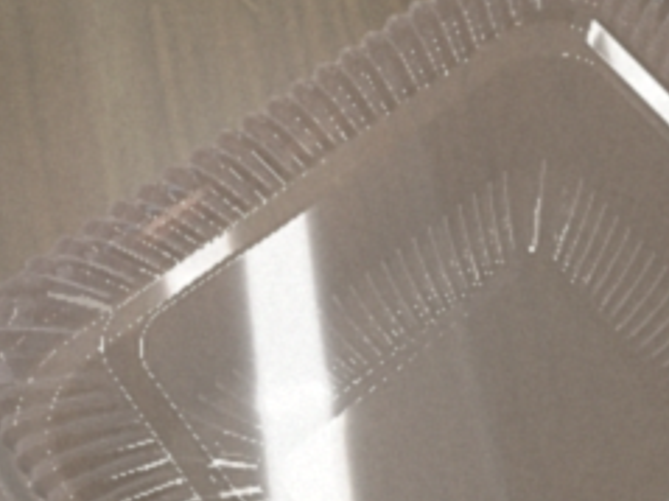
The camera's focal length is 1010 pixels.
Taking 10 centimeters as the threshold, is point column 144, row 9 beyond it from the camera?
yes

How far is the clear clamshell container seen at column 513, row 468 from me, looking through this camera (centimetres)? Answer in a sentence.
The depth is 10.6 centimeters.

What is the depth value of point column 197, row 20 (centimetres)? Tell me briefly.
About 23.7 centimeters.

